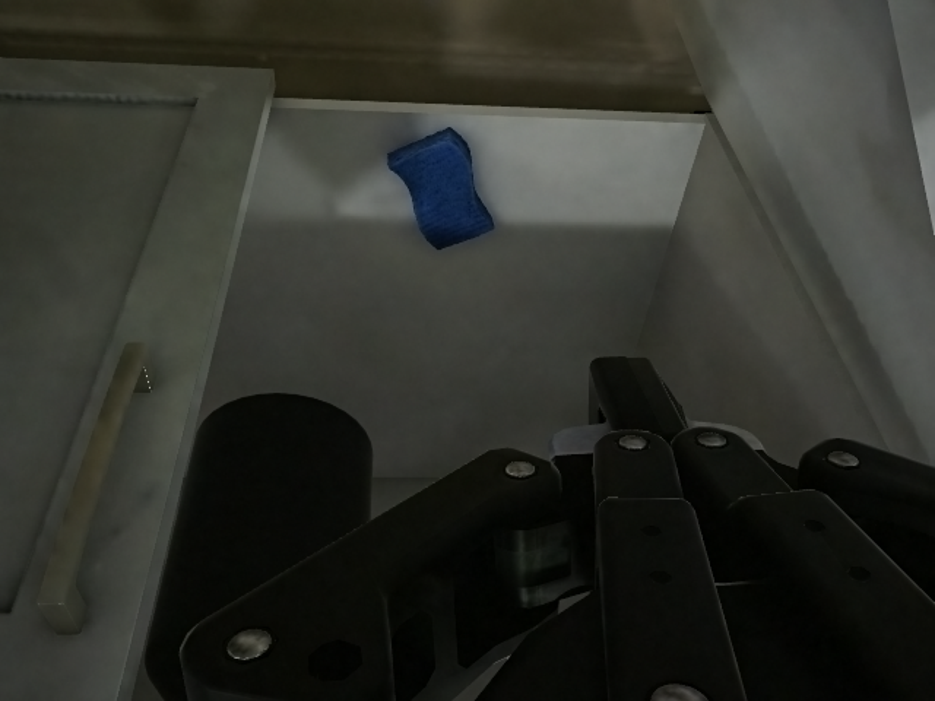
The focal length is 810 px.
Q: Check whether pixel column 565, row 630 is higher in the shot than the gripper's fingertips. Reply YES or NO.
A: NO
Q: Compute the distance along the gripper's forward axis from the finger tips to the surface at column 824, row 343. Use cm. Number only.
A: 36.8
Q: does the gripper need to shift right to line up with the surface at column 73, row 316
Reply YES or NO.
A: NO
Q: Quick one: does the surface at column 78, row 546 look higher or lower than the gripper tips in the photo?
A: lower
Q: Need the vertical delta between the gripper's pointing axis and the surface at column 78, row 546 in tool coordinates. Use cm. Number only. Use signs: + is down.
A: 14.0
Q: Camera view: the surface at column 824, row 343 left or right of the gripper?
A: right
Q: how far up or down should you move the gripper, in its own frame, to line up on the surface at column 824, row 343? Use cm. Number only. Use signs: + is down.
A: 12.6
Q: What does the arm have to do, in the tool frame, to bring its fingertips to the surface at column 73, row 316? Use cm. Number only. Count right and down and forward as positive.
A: (-27.9, 9.3, 33.4)
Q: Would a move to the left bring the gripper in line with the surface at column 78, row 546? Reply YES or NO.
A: YES
